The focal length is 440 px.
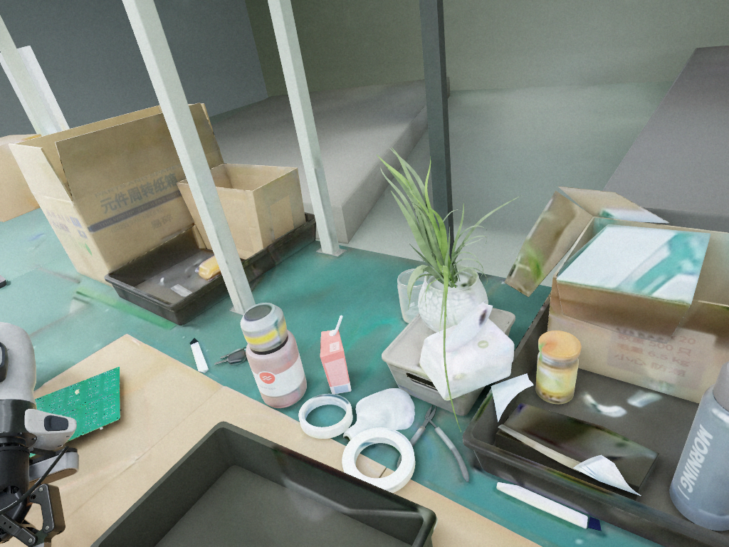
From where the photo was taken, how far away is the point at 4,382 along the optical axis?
23.57 inches

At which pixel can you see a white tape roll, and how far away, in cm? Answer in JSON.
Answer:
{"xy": [318, 433], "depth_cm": 74.9}

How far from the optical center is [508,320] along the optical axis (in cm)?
82.8

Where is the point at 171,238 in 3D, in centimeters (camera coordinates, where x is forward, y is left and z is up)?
(142.4, 62.5, 11.2)

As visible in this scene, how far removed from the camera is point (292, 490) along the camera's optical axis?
674 millimetres

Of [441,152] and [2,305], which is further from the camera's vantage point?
[2,305]

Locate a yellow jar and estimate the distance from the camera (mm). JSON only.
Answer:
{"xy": [553, 376], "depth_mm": 719}

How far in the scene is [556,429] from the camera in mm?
669

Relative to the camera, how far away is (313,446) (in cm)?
74.6

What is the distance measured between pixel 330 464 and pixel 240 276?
1.797ft

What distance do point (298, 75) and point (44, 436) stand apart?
3.005ft

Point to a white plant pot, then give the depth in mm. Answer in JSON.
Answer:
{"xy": [461, 295], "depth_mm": 762}

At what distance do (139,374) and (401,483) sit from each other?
2.123 feet

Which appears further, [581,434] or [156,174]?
[156,174]

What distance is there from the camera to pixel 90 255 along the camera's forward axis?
1344 millimetres

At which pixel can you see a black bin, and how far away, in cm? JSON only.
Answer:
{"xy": [181, 258], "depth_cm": 145.5}

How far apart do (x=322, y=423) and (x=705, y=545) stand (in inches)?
21.68

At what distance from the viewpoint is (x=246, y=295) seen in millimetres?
1119

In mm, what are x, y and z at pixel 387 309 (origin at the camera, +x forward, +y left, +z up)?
(1067, -56, -87)

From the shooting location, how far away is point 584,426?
665 mm

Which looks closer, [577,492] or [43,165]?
[577,492]
